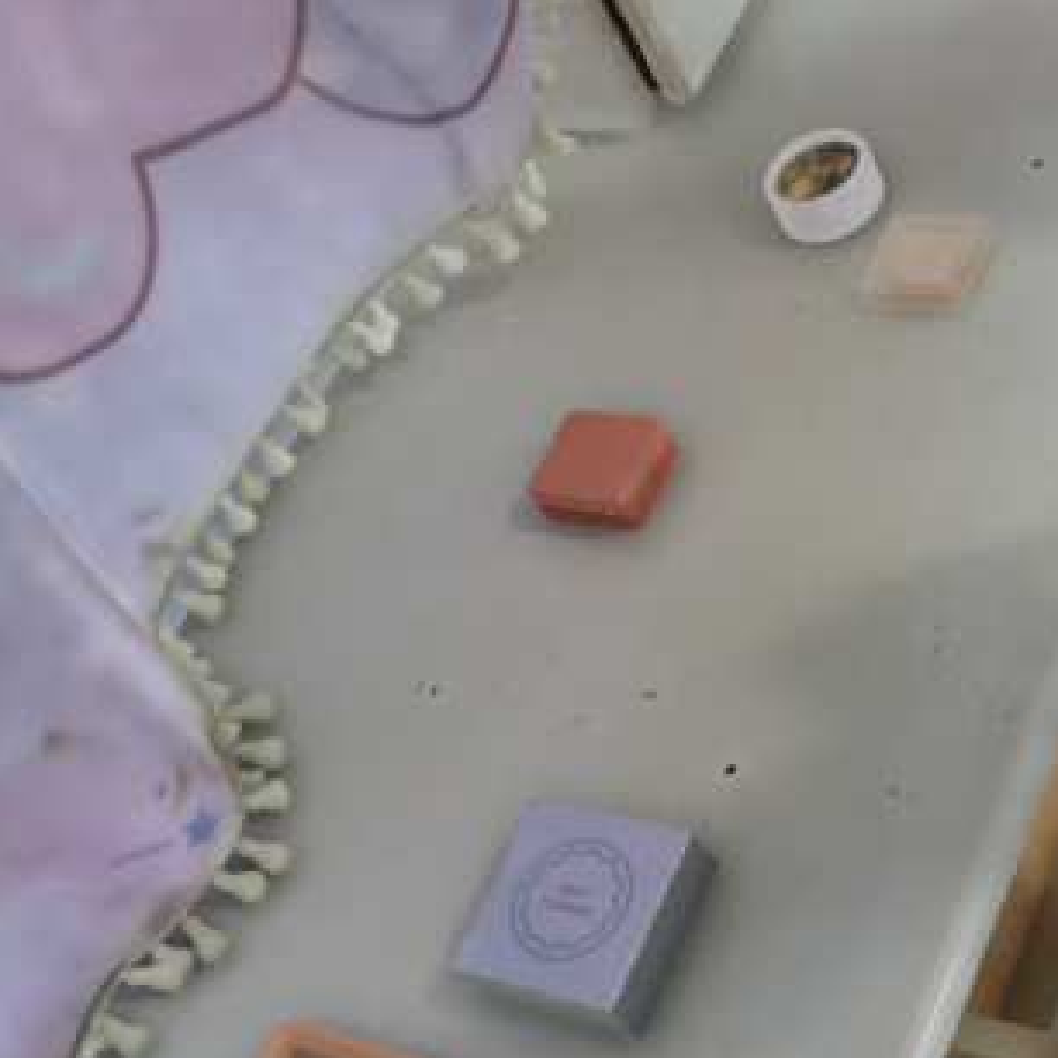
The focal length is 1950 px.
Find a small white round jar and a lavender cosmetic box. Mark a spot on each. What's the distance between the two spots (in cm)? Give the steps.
Small white round jar: pixel (866, 178), depth: about 77.8 cm
Lavender cosmetic box: pixel (568, 924), depth: about 61.8 cm
Offset in the image plane: about 29.4 cm
Depth offset = 77.8 - 61.8 = 16.0 cm
Straight-line distance = sqrt(offset in the image plane^2 + depth offset^2) = sqrt(29.4^2 + 16.0^2) = 33.5 cm
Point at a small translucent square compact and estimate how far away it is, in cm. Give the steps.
Pixel: (935, 261)
Opposite edges: (872, 259), (981, 265)
Size in pixels = sqrt((981 - 872)^2 + (265 - 259)^2) = 109 px
Real size: about 4.4 cm
Depth = focal length * real size / size in pixels = 1950 * 4.4 / 109 = 78.7 cm
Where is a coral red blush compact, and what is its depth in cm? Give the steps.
Pixel: (617, 451)
Opposite edges: (576, 524), (630, 415)
Size in pixels = sqrt((630 - 576)^2 + (524 - 415)^2) = 122 px
Real size: about 4.7 cm
Depth = focal length * real size / size in pixels = 1950 * 4.7 / 122 = 75.1 cm
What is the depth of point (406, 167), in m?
0.784
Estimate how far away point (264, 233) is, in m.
0.779
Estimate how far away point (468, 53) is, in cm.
75.8
